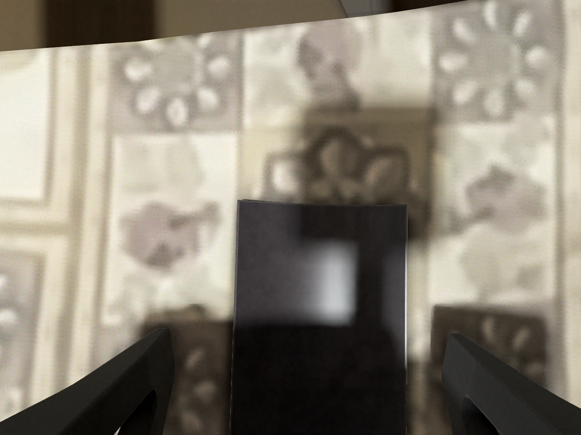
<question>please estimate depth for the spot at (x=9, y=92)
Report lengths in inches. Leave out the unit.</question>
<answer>5.4</answer>
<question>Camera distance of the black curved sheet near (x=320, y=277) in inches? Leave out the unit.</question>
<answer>5.4</answer>
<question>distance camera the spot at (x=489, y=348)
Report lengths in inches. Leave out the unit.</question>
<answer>5.4</answer>
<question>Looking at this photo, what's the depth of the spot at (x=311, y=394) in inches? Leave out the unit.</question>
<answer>5.2</answer>
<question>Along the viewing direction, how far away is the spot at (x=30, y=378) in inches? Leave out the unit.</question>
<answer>5.2</answer>
